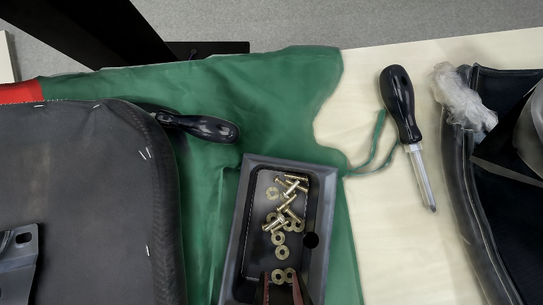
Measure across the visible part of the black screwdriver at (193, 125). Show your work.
Actual span ≈ 2.6 cm
Edge pixels: (191, 134), (196, 114)
Span in the image = √((196 - 191)² + (134 - 114)²) = 21 px
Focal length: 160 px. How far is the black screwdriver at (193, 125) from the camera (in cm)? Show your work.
Distance = focal length · actual span / span in the image = 160 · 2.6 / 21 = 19.8 cm
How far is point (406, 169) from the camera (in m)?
0.23
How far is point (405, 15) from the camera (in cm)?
113.1
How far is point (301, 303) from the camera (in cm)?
11.8
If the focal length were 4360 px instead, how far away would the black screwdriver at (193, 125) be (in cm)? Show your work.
Distance = focal length · actual span / span in the image = 4360 · 2.6 / 21 = 539.8 cm
